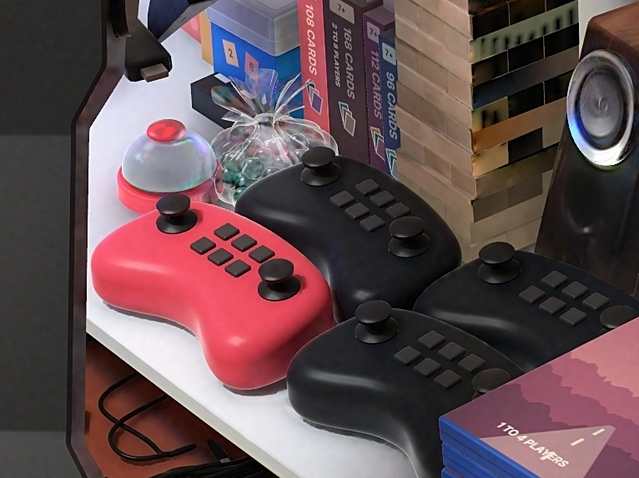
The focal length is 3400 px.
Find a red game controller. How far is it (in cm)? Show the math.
Pixel: (176, 247)
Edges: (186, 327), (258, 224)
Size in pixels = √((258 − 186)² + (327 − 224)²) = 126 px
Physical size ≈ 7.4 cm
Distance from the camera = focal length × physical size ÷ size in pixels = 3400 × 7.4 ÷ 126 = 199.7 cm
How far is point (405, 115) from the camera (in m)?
1.958
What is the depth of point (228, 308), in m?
1.860
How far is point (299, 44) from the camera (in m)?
2.057
